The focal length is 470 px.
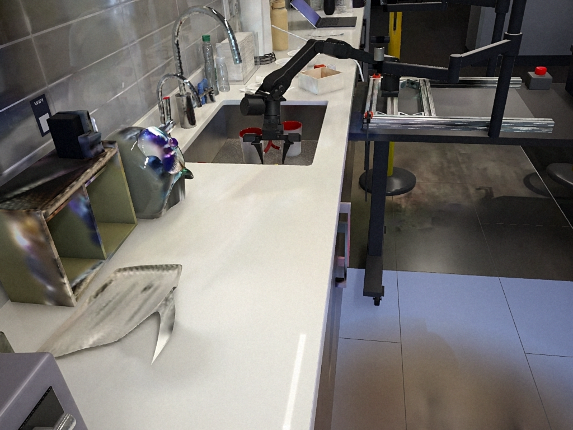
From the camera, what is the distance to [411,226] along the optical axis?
255.2 cm

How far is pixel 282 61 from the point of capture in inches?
83.13

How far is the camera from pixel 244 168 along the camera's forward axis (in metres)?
1.304

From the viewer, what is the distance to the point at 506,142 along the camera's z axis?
1.501 m

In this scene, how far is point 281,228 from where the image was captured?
3.403ft

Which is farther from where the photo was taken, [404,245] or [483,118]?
[404,245]

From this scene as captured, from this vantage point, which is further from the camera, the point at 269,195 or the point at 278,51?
the point at 278,51

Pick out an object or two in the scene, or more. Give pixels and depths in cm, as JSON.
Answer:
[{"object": "chrome sink tap", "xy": [188, 112], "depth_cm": 155.8}, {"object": "rack", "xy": [77, 234], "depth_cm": 93.1}, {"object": "laptop", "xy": [329, 24], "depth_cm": 299.0}, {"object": "gray sheet", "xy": [115, 294], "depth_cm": 86.3}, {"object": "dish soap bottle", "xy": [207, 60], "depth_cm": 180.1}, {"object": "black box", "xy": [77, 141], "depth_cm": 90.3}]

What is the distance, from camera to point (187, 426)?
637 millimetres

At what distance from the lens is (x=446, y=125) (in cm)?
156.6

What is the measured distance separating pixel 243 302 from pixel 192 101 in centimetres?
92.5

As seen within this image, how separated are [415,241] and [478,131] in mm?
982

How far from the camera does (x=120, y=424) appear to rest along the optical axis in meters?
0.644

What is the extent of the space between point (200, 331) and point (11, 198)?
38.8cm

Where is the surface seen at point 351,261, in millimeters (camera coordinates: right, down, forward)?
(319, 230, 2315)

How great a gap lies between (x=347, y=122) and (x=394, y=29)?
3.879 ft

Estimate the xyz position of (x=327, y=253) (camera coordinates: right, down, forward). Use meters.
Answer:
(0.082, 0.079, 0.951)

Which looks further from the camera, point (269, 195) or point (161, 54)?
point (161, 54)
